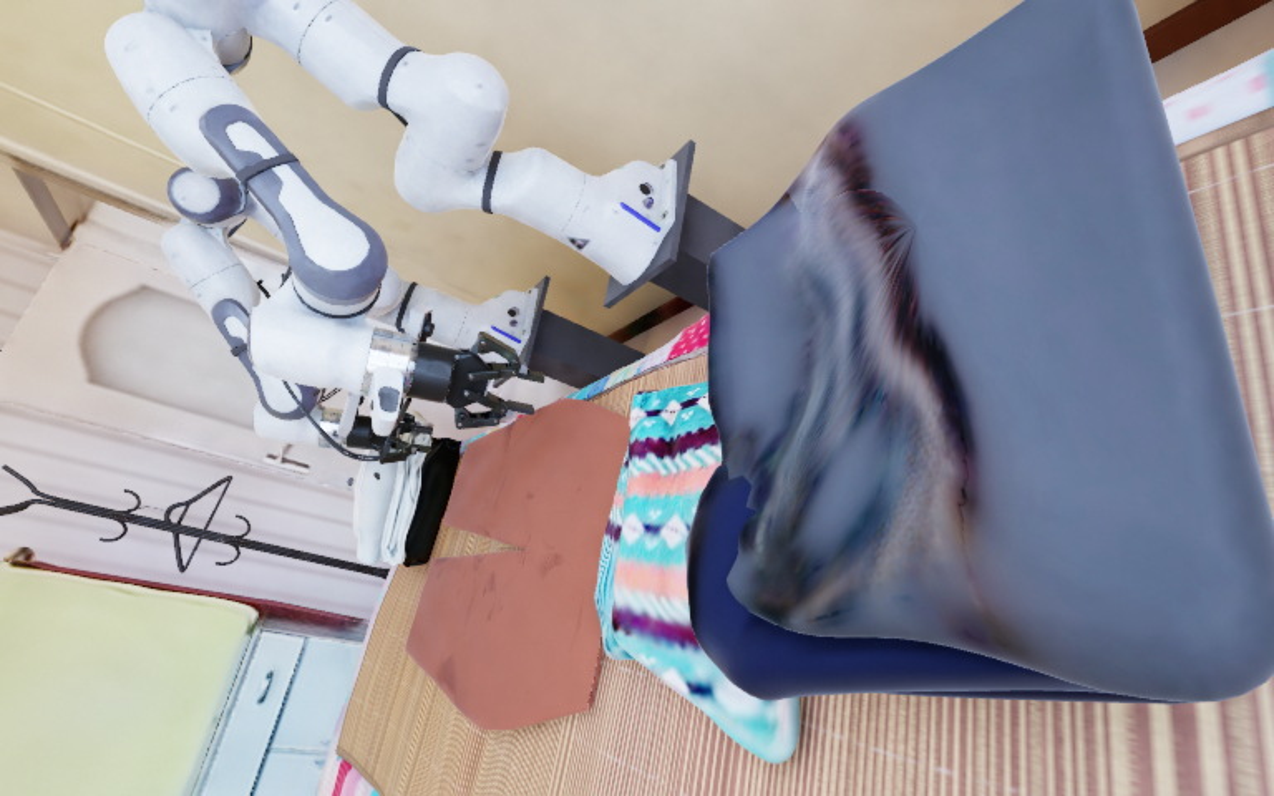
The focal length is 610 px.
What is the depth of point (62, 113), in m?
1.673
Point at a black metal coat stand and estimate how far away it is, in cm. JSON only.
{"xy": [121, 518], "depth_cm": 227.5}
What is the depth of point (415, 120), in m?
0.801
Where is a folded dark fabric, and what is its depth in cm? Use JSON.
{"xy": [1077, 392], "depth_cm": 20.4}
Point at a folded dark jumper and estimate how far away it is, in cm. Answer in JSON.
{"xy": [753, 650], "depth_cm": 34.1}
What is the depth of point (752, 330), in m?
0.420
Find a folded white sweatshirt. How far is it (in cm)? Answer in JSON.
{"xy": [374, 518], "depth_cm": 146.6}
